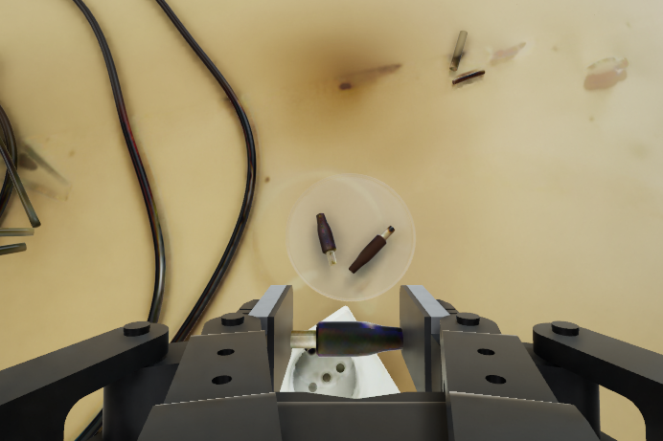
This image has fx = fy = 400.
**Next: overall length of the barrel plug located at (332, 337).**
About 0.035 metres.

